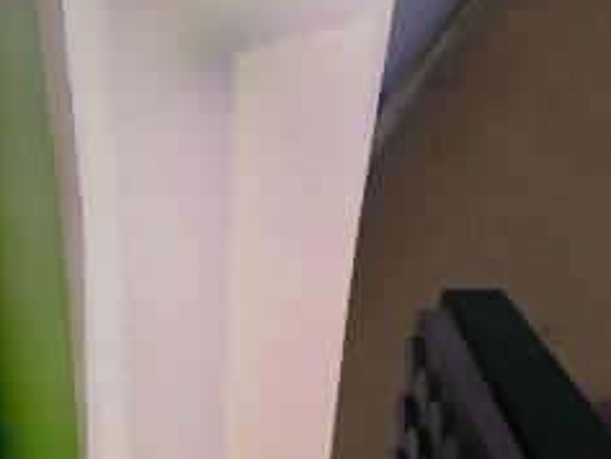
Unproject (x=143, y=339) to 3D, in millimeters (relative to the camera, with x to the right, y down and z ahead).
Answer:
(-11, 7, 69)

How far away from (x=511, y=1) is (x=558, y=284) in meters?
0.040

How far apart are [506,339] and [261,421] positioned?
0.018 metres

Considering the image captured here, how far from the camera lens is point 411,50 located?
5.55 inches

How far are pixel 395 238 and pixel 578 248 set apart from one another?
0.079 ft

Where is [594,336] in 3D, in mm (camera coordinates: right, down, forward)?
(39, 15, 155)

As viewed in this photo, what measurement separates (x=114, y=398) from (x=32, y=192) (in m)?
0.015

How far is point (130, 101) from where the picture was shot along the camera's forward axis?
0.062 m

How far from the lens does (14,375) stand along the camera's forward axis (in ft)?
0.229

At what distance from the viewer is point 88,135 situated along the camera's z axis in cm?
6.3

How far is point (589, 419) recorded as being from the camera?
7.0cm

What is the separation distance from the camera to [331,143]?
65 millimetres

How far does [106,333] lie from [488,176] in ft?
0.276

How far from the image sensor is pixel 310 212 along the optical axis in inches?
2.62

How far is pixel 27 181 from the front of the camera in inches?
2.53

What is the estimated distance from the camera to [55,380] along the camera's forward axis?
0.231 feet

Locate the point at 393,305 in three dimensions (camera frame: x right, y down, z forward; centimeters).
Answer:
(1.2, 1.1, 15.0)
